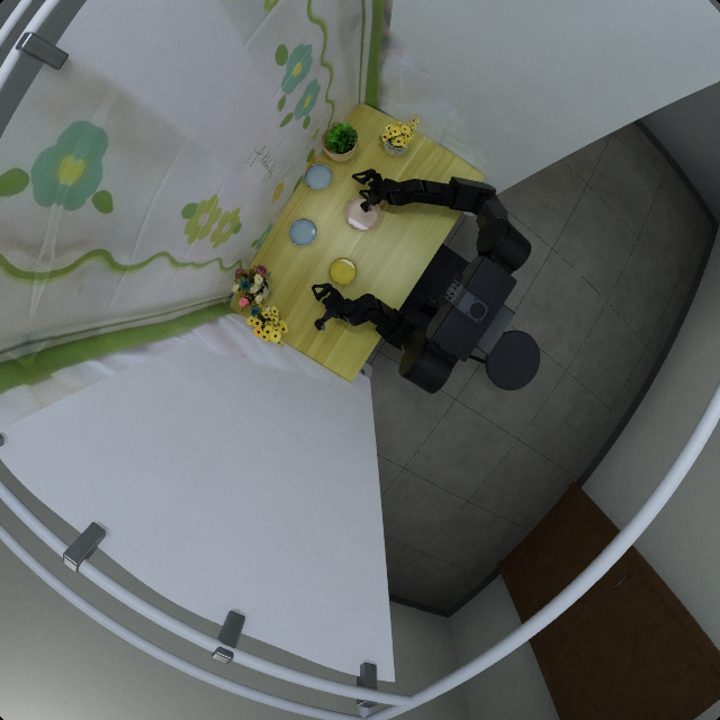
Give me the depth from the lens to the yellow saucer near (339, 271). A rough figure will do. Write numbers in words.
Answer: One hundred thirty-one centimetres
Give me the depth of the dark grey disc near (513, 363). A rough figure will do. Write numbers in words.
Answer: One hundred sixty-eight centimetres
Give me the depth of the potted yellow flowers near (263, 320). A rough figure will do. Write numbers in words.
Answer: One hundred twenty-five centimetres
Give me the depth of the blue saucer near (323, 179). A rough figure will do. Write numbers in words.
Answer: One hundred twenty-three centimetres
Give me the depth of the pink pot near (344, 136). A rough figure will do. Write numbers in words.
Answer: One hundred eight centimetres
